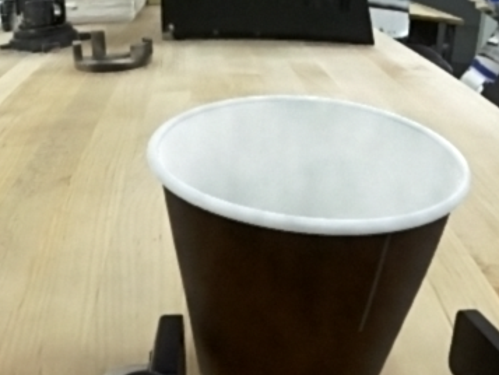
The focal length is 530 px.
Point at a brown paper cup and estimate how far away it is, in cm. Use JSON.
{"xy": [319, 294], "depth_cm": 12.2}
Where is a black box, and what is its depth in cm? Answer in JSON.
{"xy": [302, 9], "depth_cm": 74.2}
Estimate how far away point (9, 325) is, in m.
0.239
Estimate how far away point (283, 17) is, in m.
0.749
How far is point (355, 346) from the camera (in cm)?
13.8
